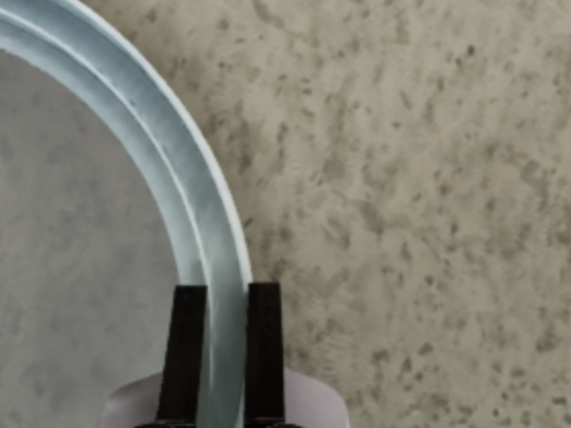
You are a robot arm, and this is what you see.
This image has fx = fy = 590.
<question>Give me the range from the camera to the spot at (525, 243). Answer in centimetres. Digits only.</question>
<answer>17</answer>
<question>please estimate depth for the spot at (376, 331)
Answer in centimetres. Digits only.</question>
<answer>17</answer>
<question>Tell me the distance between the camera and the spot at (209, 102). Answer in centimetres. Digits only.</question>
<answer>17</answer>
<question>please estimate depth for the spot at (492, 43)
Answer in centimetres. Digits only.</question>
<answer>17</answer>
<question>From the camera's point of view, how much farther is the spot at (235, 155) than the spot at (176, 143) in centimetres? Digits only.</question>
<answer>2</answer>
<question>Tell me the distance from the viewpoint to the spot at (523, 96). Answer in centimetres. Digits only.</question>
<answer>17</answer>
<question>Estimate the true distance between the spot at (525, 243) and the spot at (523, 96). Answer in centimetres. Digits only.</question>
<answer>4</answer>
